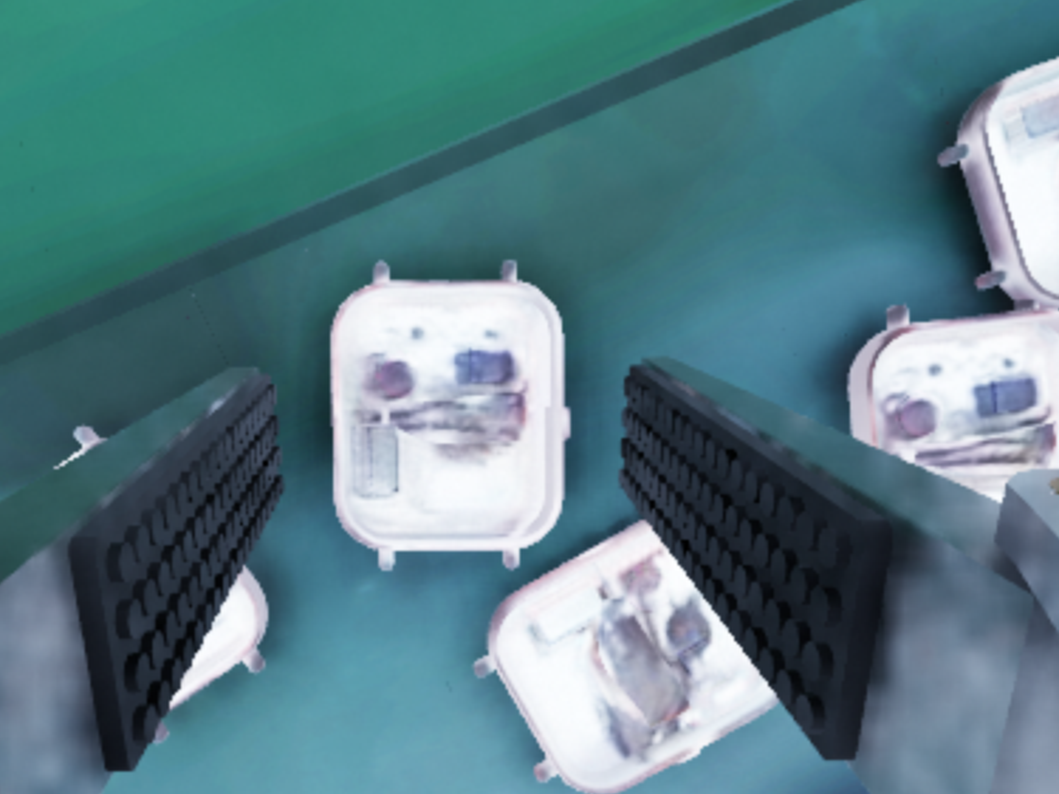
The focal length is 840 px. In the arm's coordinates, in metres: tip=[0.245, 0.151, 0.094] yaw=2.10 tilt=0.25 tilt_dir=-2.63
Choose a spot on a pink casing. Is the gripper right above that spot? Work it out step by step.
Pink casing: pixel (427, 382)
Going straight down, the gripper lands at: (448, 430)
Offset right in the picture ≈ -0.003 m
Offset up in the picture ≈ 0.009 m
Picture right, in the arm's axes = (cos(yaw), sin(yaw)) = (cos(2.10), sin(2.10)) = (-0.505, 0.863)
Picture up, in the arm's axes = (-sin(yaw), cos(yaw)) = (-0.863, -0.505)
Move = offset right × picture right + offset up × picture up = -0.003 × (-0.505, 0.863) + 0.009 × (-0.863, -0.505) = (-0.006, -0.007) m
Target = tip + move = (0.245, 0.151) + (-0.006, -0.007) = (0.239, 0.144) m
Distance to move = √((-0.006)² + (-0.007)²) = 0.009 m
Lined up (within 0.02 m)? 0.009 < 0.02, so yes
